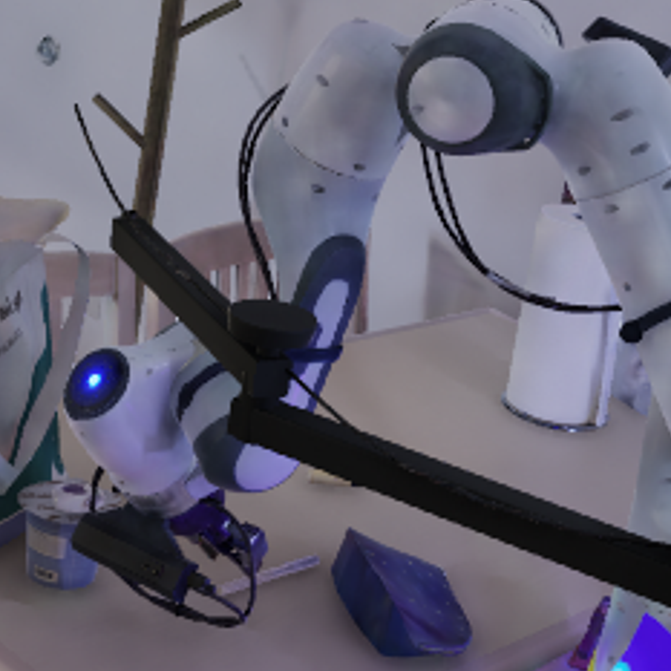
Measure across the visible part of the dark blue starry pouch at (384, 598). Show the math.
Real size: about 16.4 cm
Edge pixels: (334, 578), (471, 635)
Size in the image = sqrt((471 - 334)^2 + (635 - 578)^2) = 148 px
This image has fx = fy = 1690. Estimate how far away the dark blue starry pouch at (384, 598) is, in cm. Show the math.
Depth = focal length * real size / size in the image = 1690 * 16.4 / 148 = 187.3 cm
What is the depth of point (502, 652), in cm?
173.7
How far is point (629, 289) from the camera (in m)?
1.347
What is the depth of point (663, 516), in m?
1.387
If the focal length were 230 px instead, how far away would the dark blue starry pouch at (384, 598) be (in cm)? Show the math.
Depth = focal length * real size / size in the image = 230 * 16.4 / 148 = 25.5 cm
